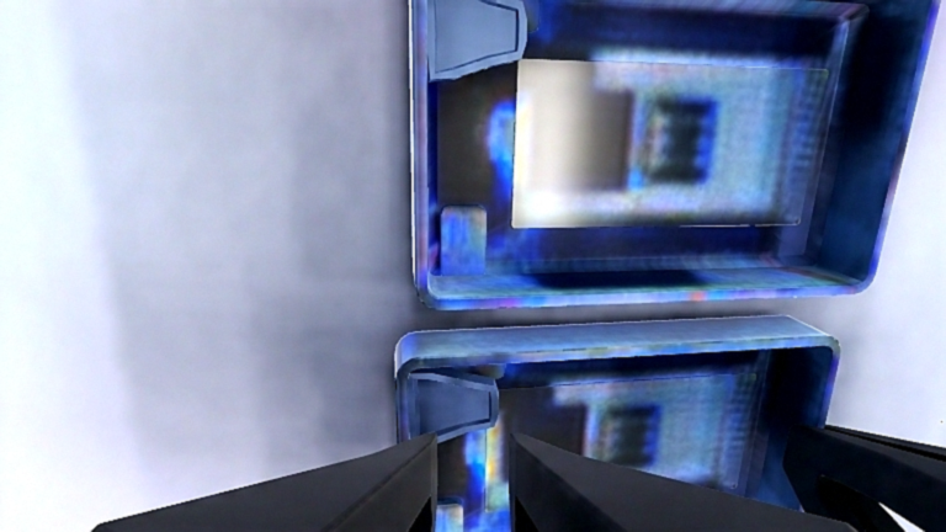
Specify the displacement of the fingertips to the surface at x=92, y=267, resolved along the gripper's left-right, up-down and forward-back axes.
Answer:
3.4 in to the left, 1.6 in up, 0.5 in forward
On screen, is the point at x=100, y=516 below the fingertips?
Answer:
Yes
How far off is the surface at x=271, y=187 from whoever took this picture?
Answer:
Around 4.6 in
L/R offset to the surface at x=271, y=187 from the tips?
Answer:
1.8 in to the left
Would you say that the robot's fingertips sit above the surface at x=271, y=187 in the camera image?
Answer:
No
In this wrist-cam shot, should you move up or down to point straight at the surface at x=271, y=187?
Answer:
Up
